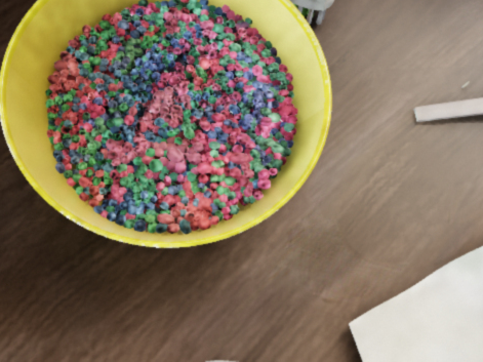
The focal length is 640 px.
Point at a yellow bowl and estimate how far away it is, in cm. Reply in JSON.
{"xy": [67, 12], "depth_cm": 36.7}
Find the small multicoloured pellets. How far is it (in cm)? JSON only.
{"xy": [230, 55], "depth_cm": 37.5}
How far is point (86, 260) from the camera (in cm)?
36.8
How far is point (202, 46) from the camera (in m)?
0.376
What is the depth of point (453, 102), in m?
0.412
